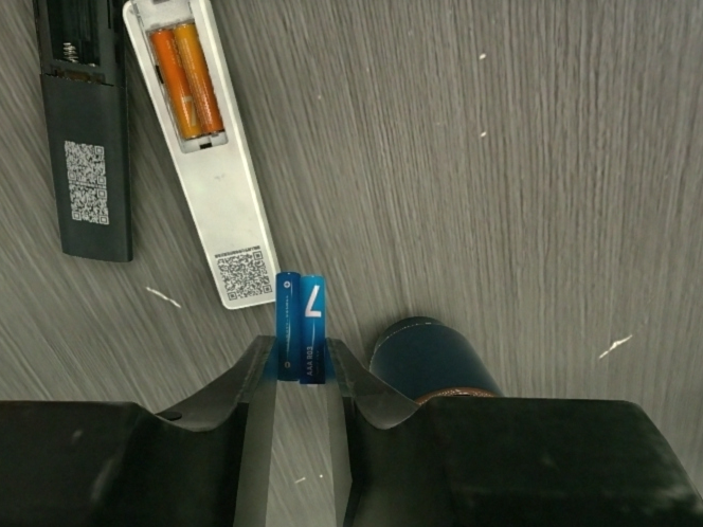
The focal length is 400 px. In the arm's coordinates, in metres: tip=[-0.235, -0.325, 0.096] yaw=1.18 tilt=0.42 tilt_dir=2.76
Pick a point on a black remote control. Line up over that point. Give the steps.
Black remote control: at (92, 151)
Where the gripper would land: (300, 314)
Gap right in the image ≈ -0.105 m
Gap up in the image ≈ 0.053 m
Image right, in the arm's axes = (cos(yaw), sin(yaw)) = (cos(1.18), sin(1.18)) = (0.381, 0.925)
Image up, in the arm's axes = (-sin(yaw), cos(yaw)) = (-0.925, 0.381)
Move = gap right * image right + gap up * image up = -0.105 * (0.381, 0.925) + 0.053 * (-0.925, 0.381) = (-0.089, -0.077) m
New position = tip + move = (-0.235, -0.325) + (-0.089, -0.077) = (-0.324, -0.402) m
Distance to move = sqrt((-0.089)^2 + (-0.077)^2) = 0.118 m
Lined up before moving (within 0.02 m)? 0.118 >= 0.02, so no
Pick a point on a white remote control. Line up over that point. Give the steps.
White remote control: at (232, 195)
Where the gripper would land: (300, 314)
Gap right in the image ≈ -0.036 m
Gap up in the image ≈ 0.033 m
Image right, in the arm's axes = (cos(yaw), sin(yaw)) = (cos(1.18), sin(1.18)) = (0.381, 0.925)
Image up, in the arm's axes = (-sin(yaw), cos(yaw)) = (-0.925, 0.381)
Move = gap right * image right + gap up * image up = -0.036 * (0.381, 0.925) + 0.033 * (-0.925, 0.381) = (-0.044, -0.021) m
New position = tip + move = (-0.235, -0.325) + (-0.044, -0.021) = (-0.279, -0.346) m
Distance to move = sqrt((-0.044)^2 + (-0.021)^2) = 0.049 m
Lined up before moving (within 0.02 m)? 0.049 >= 0.02, so no
